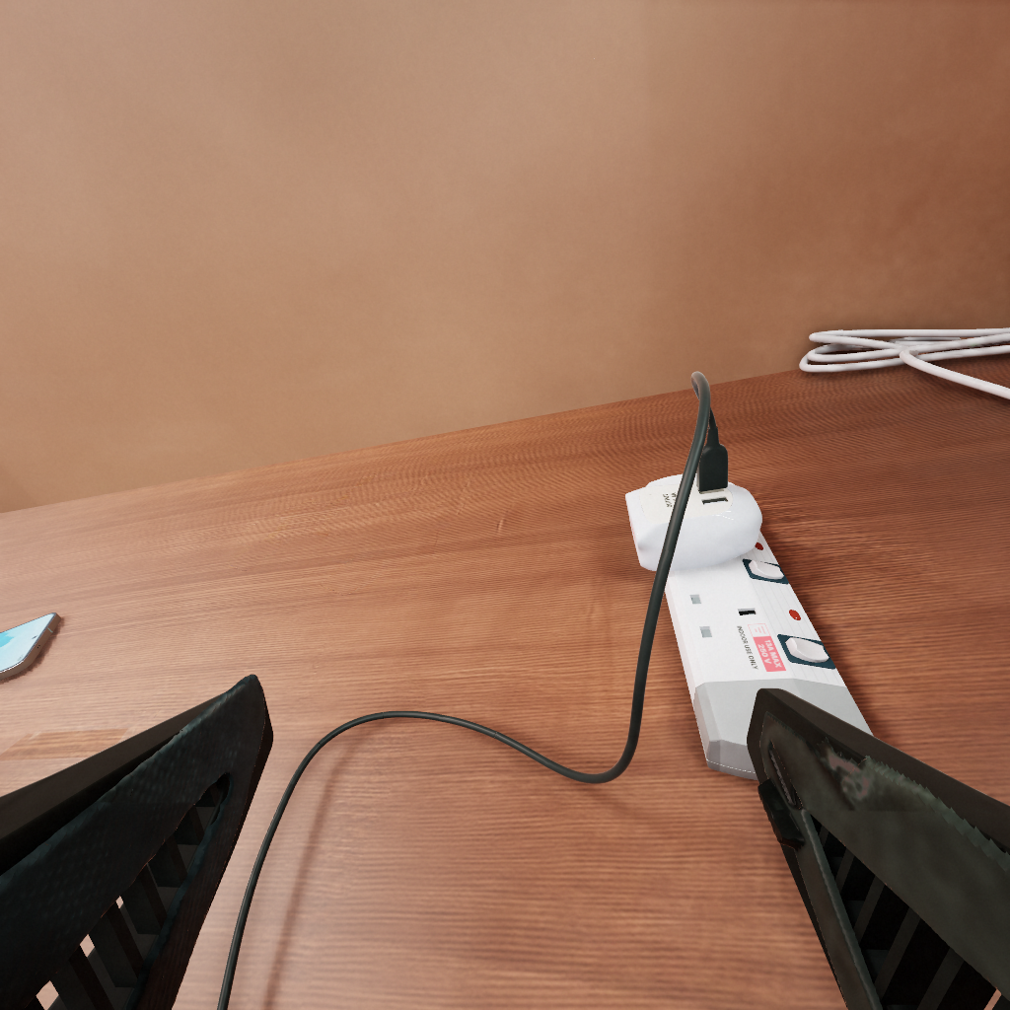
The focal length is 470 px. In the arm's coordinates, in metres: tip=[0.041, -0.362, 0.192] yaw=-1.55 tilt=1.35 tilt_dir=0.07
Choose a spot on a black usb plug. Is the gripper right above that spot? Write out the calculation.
Black usb plug: pixel (712, 460)
Spot straight below the gripper: (596, 948)
Gap right in the picture ~ 0.098 m
Gap up in the picture ~ 0.178 m
Picture right, in the arm's axes = (cos(yaw), sin(yaw)) = (cos(-1.55), sin(-1.55)) = (0.021, -1.000)
Picture up, in the arm's axes = (-sin(yaw), cos(yaw)) = (1.000, 0.021)
Move = gap right * picture right + gap up * picture up = 0.098 * (0.021, -1.000) + 0.178 * (1.000, 0.021) = (0.180, -0.094) m
New position = tip + move = (0.041, -0.362) + (0.180, -0.094) = (0.221, -0.456) m
Length of the move = sqrt(0.180**2 + (-0.094)**2) = 0.203 m
Lined up (within 0.02 m)? 0.203 >= 0.02, so no
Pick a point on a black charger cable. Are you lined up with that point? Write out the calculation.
Black charger cable: pixel (691, 469)
Spot straight below the gripper: (596, 948)
Gap right in the picture ~ 0.055 m
Gap up in the picture ~ 0.070 m
Picture right, in the arm's axes = (cos(yaw), sin(yaw)) = (cos(-1.55), sin(-1.55)) = (0.021, -1.000)
Picture up, in the arm's axes = (-sin(yaw), cos(yaw)) = (1.000, 0.021)
Move = gap right * picture right + gap up * picture up = 0.055 * (0.021, -1.000) + 0.070 * (1.000, 0.021) = (0.071, -0.054) m
New position = tip + move = (0.041, -0.362) + (0.071, -0.054) = (0.112, -0.416) m
Length of the move = sqrt(0.071**2 + (-0.054)**2) = 0.089 m
Lined up (within 0.02 m)? 0.089 >= 0.02, so no
